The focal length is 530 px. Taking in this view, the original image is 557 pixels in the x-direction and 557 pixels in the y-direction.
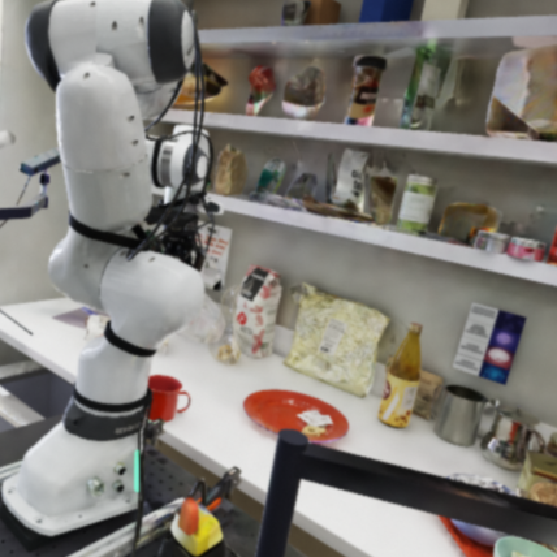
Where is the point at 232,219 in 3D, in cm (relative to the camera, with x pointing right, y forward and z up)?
(-17.1, 184.3, 20.6)

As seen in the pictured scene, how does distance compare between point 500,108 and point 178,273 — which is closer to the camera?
point 178,273

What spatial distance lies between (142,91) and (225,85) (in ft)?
3.372

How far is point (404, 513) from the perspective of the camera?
3.460ft

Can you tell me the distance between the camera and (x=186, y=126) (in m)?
1.081

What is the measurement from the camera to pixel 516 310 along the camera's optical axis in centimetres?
140.4

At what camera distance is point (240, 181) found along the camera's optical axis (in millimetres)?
1634

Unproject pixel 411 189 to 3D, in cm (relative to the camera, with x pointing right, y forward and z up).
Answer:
(31.8, 137.4, 22.0)

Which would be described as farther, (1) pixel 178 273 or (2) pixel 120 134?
(1) pixel 178 273

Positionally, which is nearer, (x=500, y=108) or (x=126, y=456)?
(x=126, y=456)

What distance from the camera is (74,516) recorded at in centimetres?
72.2

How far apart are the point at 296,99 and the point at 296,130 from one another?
16.8 centimetres

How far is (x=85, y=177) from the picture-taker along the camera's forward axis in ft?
2.028

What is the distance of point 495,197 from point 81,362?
109.6 centimetres

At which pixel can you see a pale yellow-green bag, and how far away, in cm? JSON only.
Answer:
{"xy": [329, 322], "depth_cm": 163.1}

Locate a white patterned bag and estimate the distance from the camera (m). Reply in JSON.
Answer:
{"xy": [263, 302], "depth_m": 1.655}

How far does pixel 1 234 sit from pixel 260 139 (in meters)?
0.912

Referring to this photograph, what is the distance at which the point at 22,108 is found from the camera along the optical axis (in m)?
1.600

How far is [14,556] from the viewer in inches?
26.84
